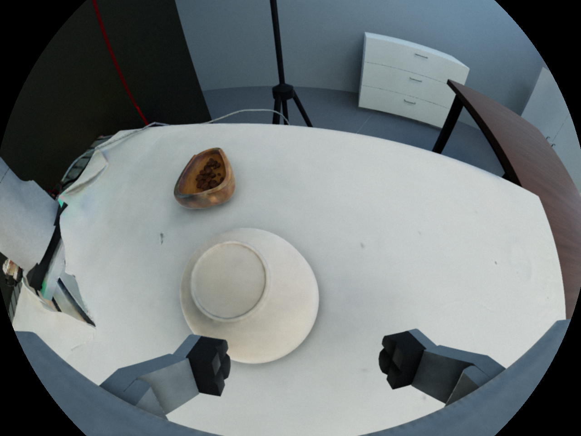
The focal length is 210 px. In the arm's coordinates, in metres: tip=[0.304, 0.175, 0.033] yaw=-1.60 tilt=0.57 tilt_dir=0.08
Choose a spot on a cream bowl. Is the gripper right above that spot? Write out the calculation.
Cream bowl: at (246, 283)
Spot straight below the gripper: (306, 343)
Error right in the image ≈ -0.035 m
Error up in the image ≈ 0.039 m
Image right, in the arm's axes = (cos(yaw), sin(yaw)) = (cos(-1.60), sin(-1.60)) = (-0.029, -1.000)
Image up, in the arm's axes = (-sin(yaw), cos(yaw)) = (1.000, -0.029)
Move = error right · image right + error up · image up = -0.035 · (-0.029, -1.000) + 0.039 · (1.000, -0.029) = (0.040, 0.034) m
Target = tip + move = (0.304, 0.175) + (0.040, 0.034) = (0.344, 0.209) m
Distance to move = √(0.040² + 0.034²) = 0.052 m
Lined up (within 0.02 m)? 0.052 ≥ 0.02, so no
